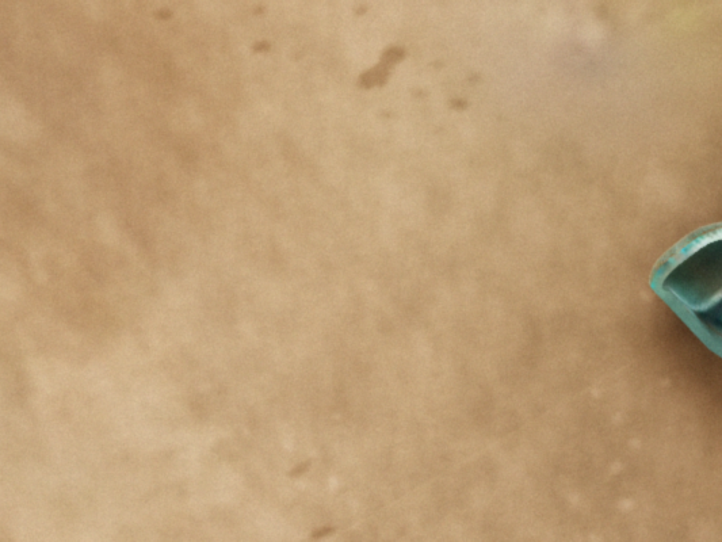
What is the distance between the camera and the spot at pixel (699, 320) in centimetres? approximately 22.0 cm
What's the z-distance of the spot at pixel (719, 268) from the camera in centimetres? approximately 22.5 cm
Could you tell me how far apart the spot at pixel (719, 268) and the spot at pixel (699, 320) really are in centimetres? approximately 1.4 cm
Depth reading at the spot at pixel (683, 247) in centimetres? approximately 21.0 cm
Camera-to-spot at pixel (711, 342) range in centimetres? approximately 21.6 cm
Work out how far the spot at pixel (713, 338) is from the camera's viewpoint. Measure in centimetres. approximately 21.6 cm
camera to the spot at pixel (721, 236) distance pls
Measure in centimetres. approximately 20.8 cm
